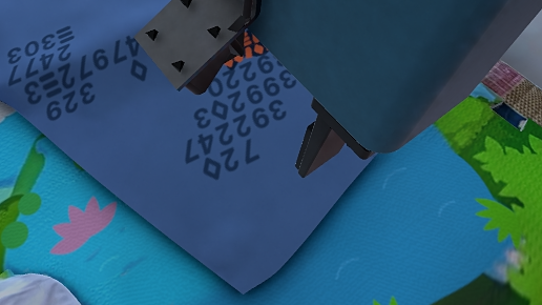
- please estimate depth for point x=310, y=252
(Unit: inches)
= 18.1
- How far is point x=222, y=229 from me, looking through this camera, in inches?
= 18.0
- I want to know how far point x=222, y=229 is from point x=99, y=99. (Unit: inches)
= 8.0
